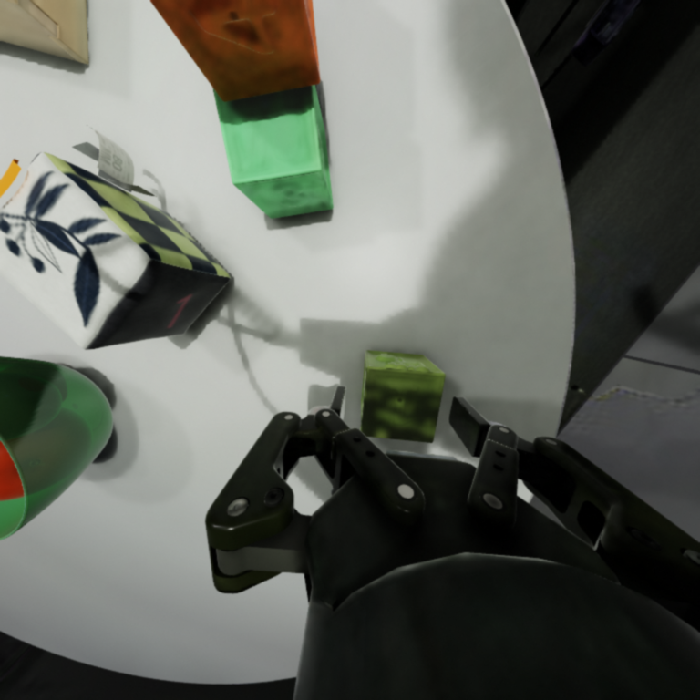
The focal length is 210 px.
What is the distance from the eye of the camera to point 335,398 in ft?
0.435

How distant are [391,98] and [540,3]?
118.7cm

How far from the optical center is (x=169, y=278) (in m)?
0.129

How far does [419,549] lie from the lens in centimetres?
5.6

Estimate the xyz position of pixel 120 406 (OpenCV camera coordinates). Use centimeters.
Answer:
(-24.8, 6.1, 22.8)

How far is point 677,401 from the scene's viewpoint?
69.2 centimetres

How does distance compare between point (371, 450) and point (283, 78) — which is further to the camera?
point (283, 78)

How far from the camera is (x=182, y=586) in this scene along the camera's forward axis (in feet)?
0.948

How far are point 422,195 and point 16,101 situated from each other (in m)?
0.332

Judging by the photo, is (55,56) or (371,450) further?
(55,56)

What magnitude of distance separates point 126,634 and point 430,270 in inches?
26.32

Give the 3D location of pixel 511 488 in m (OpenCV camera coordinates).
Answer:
(0.052, 0.045, 0.068)

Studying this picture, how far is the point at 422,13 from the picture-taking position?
5.51 inches

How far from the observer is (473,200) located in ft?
0.533

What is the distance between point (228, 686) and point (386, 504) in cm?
84.3

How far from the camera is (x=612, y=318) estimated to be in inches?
33.56

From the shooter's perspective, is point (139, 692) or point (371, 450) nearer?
point (371, 450)

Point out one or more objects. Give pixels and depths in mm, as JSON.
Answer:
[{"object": "green block", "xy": [411, 411], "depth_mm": 151}]
